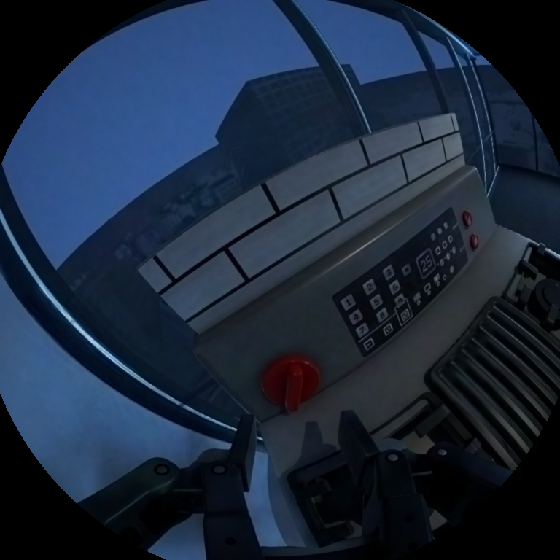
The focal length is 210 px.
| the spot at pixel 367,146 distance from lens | 121 millimeters |
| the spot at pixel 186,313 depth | 136 millimeters |
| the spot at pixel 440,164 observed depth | 147 millimeters |
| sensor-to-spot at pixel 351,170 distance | 126 millimeters |
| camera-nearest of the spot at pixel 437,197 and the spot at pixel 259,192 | the spot at pixel 259,192 |
